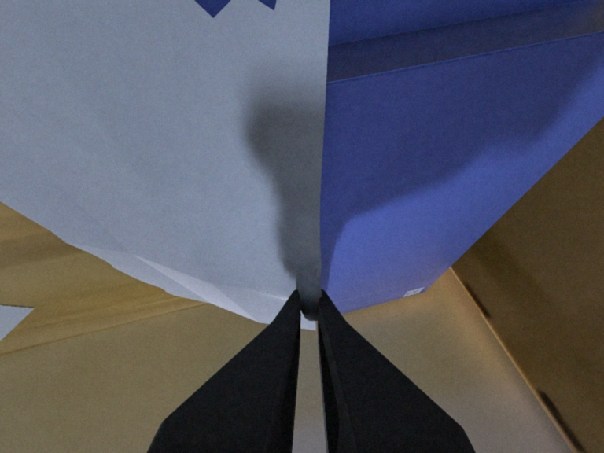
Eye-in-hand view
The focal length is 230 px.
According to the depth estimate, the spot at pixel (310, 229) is 3.5 inches from the camera.
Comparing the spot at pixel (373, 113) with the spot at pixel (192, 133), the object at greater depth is the spot at pixel (373, 113).
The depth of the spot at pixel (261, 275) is 4.9 inches.
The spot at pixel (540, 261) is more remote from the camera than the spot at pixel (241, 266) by 4.1 inches.
